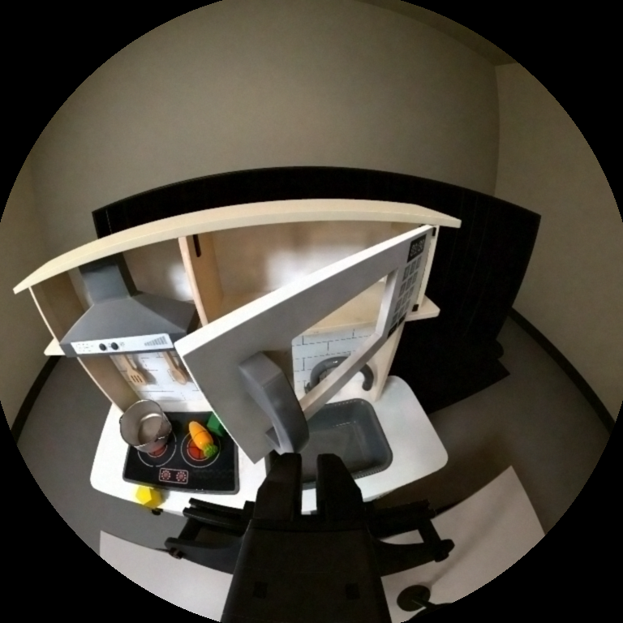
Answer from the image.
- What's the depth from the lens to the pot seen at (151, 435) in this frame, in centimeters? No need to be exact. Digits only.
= 36
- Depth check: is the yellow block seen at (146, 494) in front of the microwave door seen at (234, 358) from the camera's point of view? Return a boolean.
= false
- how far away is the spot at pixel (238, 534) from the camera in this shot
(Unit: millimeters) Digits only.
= 51
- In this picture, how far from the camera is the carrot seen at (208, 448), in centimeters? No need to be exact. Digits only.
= 33
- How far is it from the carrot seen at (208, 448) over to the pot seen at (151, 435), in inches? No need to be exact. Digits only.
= 7
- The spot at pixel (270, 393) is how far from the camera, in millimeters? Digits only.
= 78
